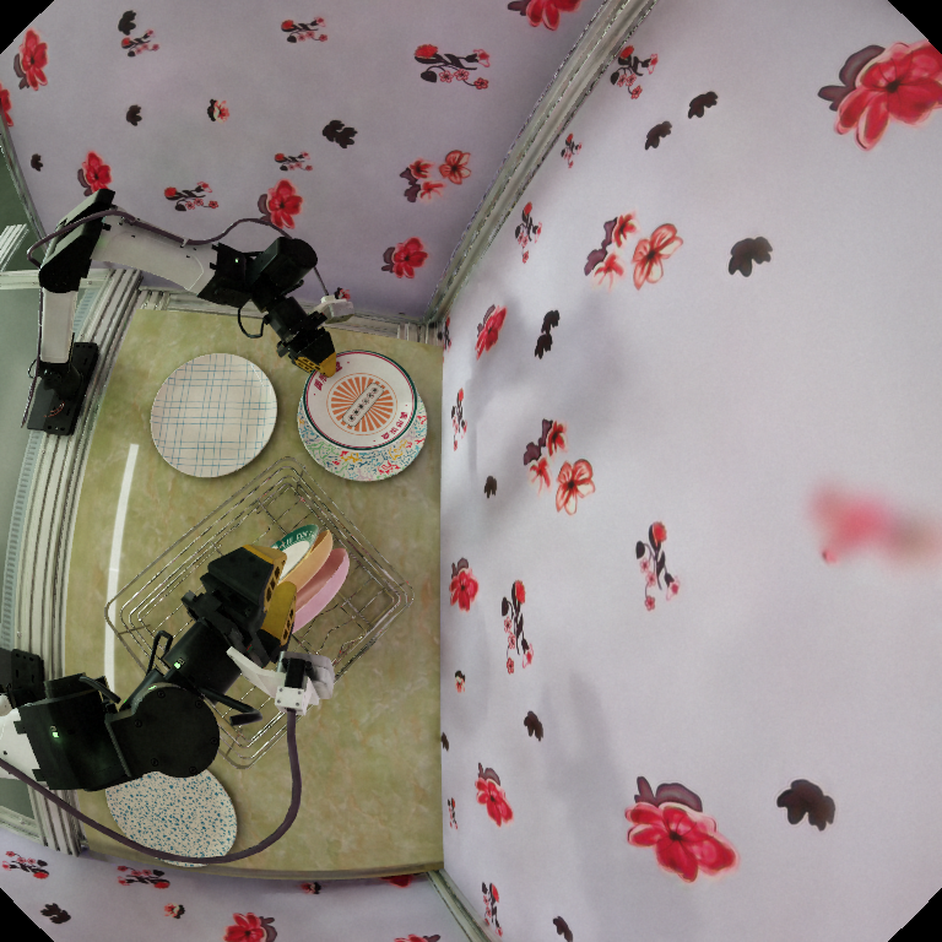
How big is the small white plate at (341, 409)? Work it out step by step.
True span ≈ 18.0 cm
Edge pixels: (303, 401), (418, 401)
Span in the image = 418 - 303 = 115 px
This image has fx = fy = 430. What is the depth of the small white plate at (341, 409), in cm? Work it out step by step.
Depth = focal length * true span / span in the image = 430 * 18.0 / 115 = 67.3 cm
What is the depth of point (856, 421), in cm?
17.0
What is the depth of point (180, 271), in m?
0.45
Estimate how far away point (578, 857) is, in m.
0.30
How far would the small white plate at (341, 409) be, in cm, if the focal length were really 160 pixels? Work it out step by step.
Depth = focal length * true span / span in the image = 160 * 18.0 / 115 = 25.0 cm
